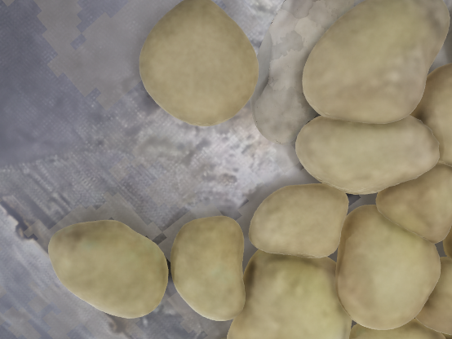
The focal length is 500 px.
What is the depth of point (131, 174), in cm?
31.9
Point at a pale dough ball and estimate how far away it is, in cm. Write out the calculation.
Position in the image: (188, 50)
Endpoints: (156, 23), (241, 108)
Size in the image = √((241 - 156)² + (108 - 23)²) = 120 px
True size ≈ 6.4 cm
Depth = focal length · true size / size in the image = 500 · 6.4 / 120 = 26.7 cm
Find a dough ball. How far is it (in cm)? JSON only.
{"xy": [380, 266], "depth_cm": 28.4}
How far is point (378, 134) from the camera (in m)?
0.266
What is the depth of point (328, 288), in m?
0.297
